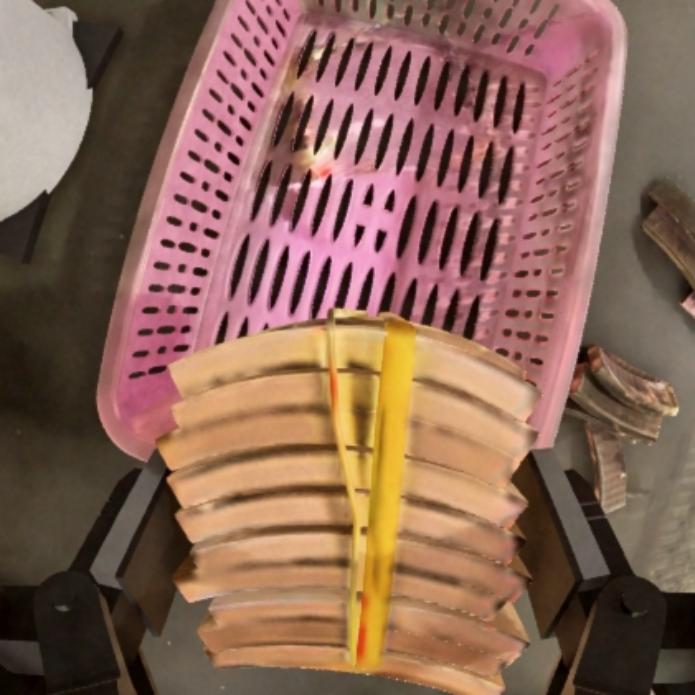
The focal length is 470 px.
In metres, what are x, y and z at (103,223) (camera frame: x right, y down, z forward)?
(-0.153, -0.073, 0.260)

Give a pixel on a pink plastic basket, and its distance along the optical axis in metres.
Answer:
(562,52), 0.211 metres

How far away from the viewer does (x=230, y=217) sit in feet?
0.83

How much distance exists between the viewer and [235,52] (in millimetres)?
197

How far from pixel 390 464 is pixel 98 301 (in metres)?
0.25

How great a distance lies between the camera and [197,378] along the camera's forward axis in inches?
3.25

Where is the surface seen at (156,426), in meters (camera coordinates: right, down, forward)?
(-0.091, 0.040, 0.213)

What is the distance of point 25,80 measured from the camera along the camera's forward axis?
192 millimetres

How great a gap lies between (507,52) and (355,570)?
0.29 metres

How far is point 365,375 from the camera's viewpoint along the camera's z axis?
8.2 cm

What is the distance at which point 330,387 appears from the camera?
0.264 ft

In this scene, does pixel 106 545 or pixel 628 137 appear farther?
pixel 628 137

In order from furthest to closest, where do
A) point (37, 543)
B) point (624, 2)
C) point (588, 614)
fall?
point (37, 543) > point (624, 2) > point (588, 614)

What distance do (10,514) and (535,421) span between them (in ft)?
1.18

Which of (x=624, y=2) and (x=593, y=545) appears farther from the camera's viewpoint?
(x=624, y=2)

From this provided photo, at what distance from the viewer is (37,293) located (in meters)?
0.27

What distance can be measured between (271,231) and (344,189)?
0.152 feet

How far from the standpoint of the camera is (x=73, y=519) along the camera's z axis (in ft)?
0.92
